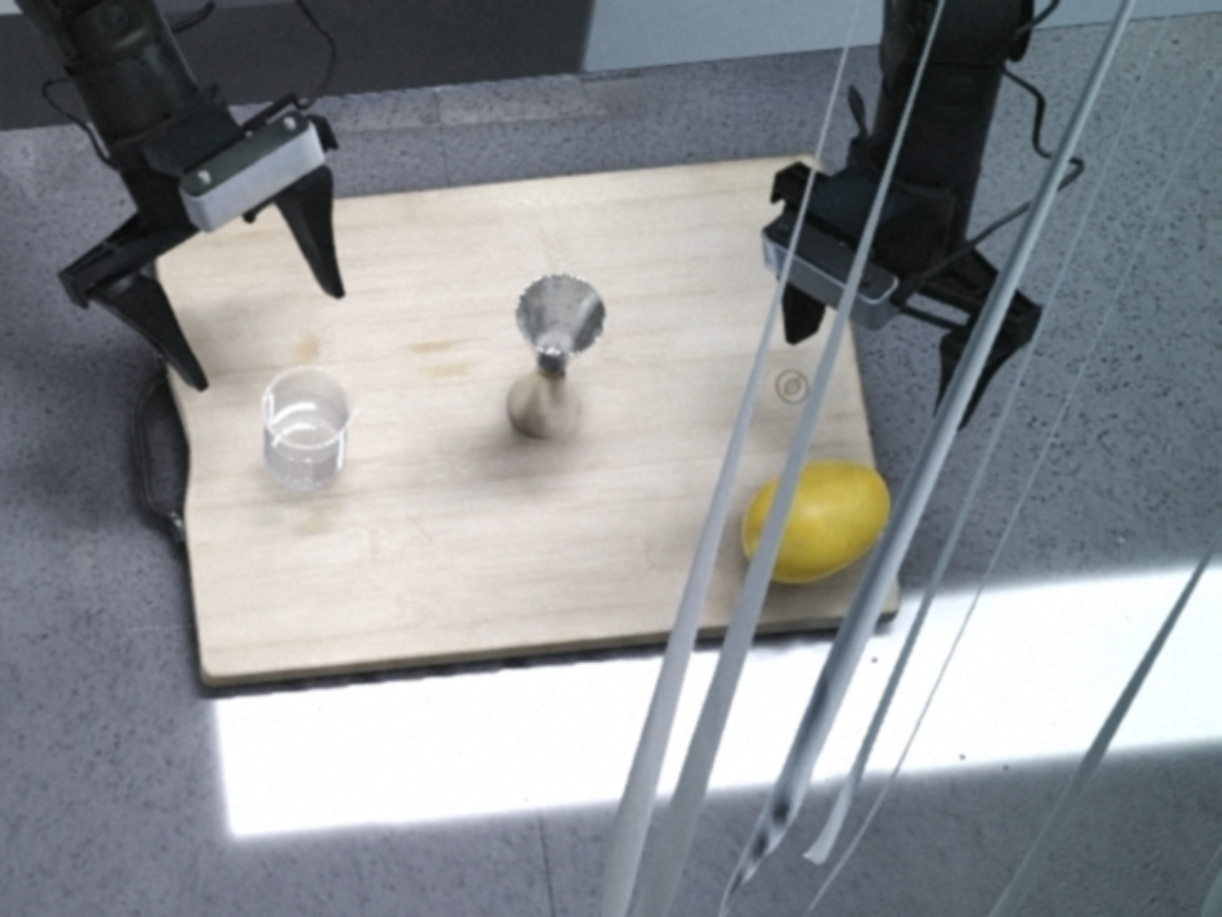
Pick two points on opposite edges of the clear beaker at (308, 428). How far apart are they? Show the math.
True size ≈ 4.6 cm
Opposite edges: (262, 414), (344, 440)
Size in pixels = √((344 − 262)² + (440 − 414)²) = 86 px
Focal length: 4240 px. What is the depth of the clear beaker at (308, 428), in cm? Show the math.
Depth = focal length × true size / size in pixels = 4240 × 4.6 / 86 = 226.8 cm
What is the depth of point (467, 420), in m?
2.300
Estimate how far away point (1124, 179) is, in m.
2.379
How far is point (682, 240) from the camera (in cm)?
234.2
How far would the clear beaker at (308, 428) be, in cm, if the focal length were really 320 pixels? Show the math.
Depth = focal length × true size / size in pixels = 320 × 4.6 / 86 = 17.1 cm
